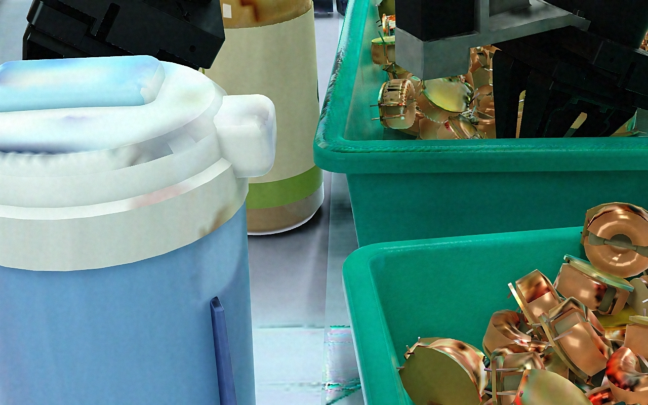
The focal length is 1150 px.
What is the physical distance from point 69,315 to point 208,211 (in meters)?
0.045

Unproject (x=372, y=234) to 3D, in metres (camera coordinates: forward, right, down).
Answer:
(0.588, 0.025, 0.016)

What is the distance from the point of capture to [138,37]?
40.4 centimetres

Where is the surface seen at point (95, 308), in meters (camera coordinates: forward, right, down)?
(0.300, -0.060, 0.027)

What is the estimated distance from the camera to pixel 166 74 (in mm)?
335

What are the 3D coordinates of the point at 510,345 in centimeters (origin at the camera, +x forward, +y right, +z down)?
(45.3, 7.3, 5.6)

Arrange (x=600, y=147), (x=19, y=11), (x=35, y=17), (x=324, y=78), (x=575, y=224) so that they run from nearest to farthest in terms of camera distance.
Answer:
(x=35, y=17) < (x=600, y=147) < (x=575, y=224) < (x=324, y=78) < (x=19, y=11)

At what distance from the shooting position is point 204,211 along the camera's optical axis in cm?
30.3

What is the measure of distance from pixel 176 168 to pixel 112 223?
21 millimetres

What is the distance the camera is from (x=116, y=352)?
1.009ft

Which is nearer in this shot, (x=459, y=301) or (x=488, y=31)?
(x=459, y=301)

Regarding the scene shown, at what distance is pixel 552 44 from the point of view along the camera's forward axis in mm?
594

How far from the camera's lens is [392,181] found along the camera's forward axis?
0.570 metres

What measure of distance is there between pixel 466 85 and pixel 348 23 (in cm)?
8.4

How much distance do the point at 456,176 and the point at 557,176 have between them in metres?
0.048

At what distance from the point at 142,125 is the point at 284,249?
1.060ft

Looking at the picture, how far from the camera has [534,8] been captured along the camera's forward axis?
579mm

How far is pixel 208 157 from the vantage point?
0.997 feet

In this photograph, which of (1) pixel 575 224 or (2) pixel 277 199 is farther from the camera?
(2) pixel 277 199

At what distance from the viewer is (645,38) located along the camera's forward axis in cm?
75.5

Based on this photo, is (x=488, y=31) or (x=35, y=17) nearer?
(x=35, y=17)

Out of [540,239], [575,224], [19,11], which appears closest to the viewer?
[540,239]

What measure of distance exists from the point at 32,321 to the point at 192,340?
4.3cm
